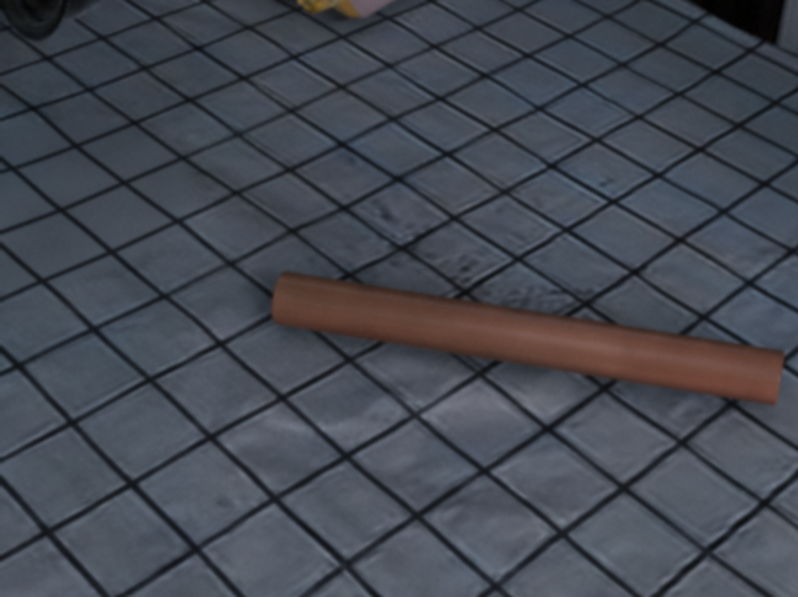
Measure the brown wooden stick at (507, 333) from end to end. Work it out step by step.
True size ~ 23.8 cm
Opposite edges: (273, 296), (780, 378)
Size in pixels = sqrt((780 - 273)**2 + (378 - 296)**2) = 514 px
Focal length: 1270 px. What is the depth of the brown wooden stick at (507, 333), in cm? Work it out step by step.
Depth = focal length * true size / size in pixels = 1270 * 23.8 / 514 = 58.8 cm
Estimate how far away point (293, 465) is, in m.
0.548
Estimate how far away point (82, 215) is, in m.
0.669
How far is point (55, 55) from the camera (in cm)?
78.6
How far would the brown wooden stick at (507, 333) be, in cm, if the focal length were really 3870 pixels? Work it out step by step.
Depth = focal length * true size / size in pixels = 3870 * 23.8 / 514 = 179.2 cm
